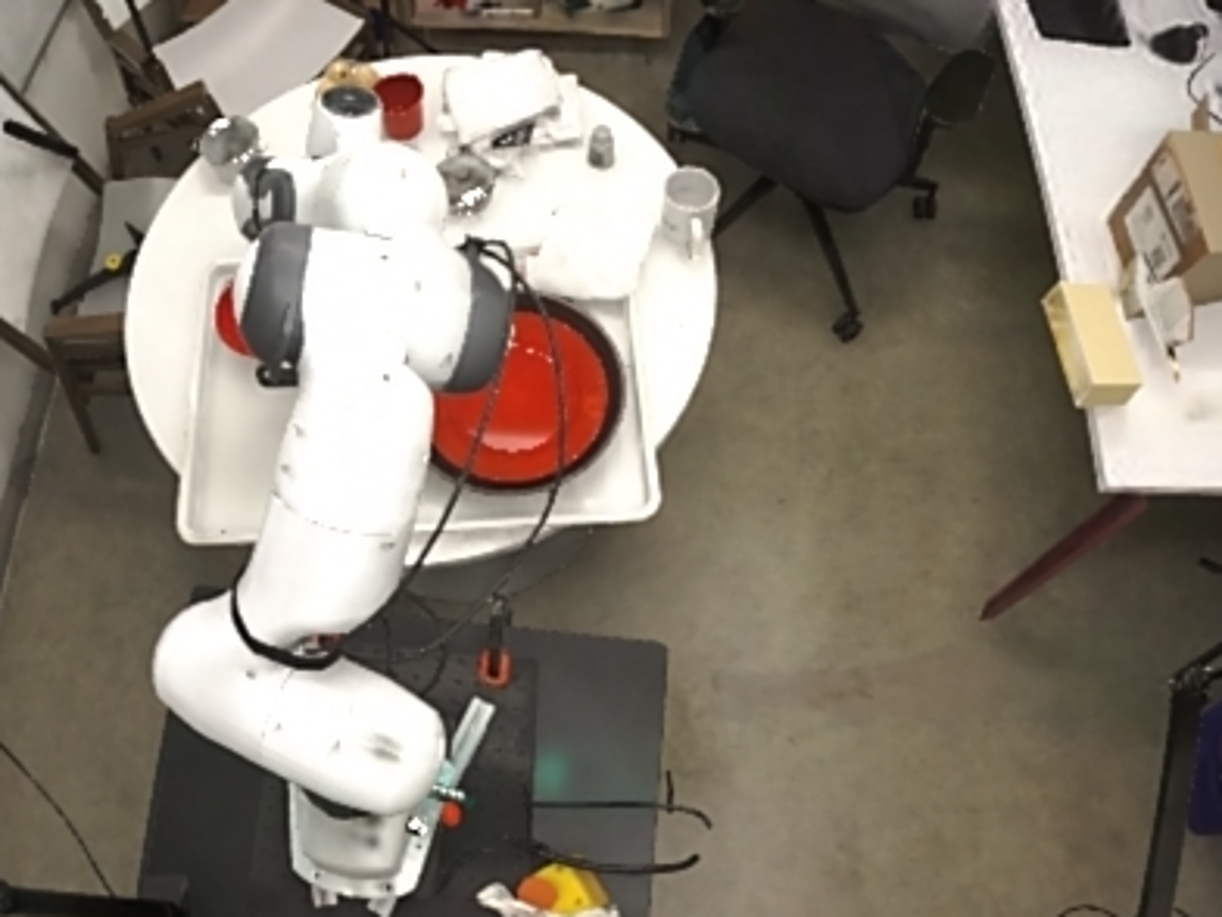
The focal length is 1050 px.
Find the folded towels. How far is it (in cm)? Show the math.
Position in the image: (503, 79)
Endpoints: (449, 108), (547, 69)
Size in pixels = √((547 - 449)² + (108 - 69)²) = 105 px
True size ≈ 17.0 cm
Distance = focal length · true size / size in pixels = 1050 · 17.0 / 105 = 170.0 cm
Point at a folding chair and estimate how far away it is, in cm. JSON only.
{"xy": [10, 179], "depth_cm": 174.6}
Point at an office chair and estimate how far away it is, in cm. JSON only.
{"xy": [808, 63], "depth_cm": 209.4}
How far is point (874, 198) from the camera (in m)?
1.960
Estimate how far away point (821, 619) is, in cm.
204.5
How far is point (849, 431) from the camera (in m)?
2.248
